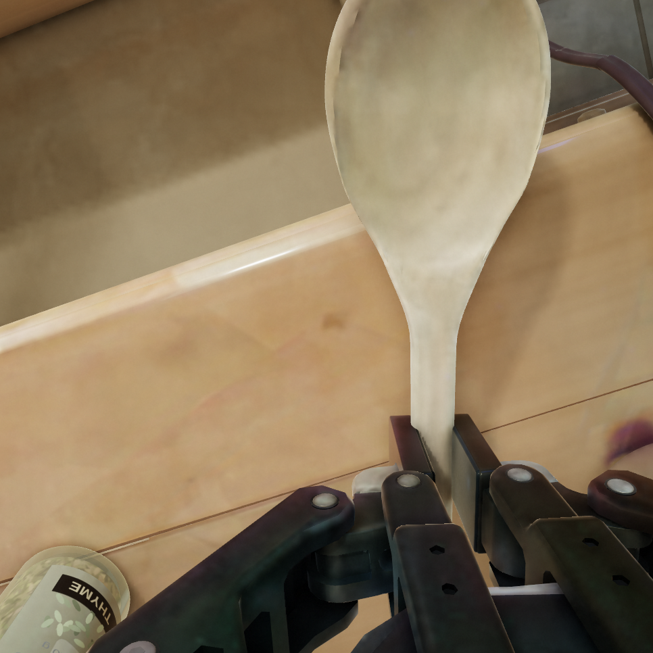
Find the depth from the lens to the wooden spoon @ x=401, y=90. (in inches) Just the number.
5.6
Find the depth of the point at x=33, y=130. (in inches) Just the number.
16.1
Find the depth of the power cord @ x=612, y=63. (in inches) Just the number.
7.3
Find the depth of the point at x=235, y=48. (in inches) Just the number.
15.6
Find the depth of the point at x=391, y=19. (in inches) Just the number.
5.3
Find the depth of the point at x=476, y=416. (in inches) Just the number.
7.8
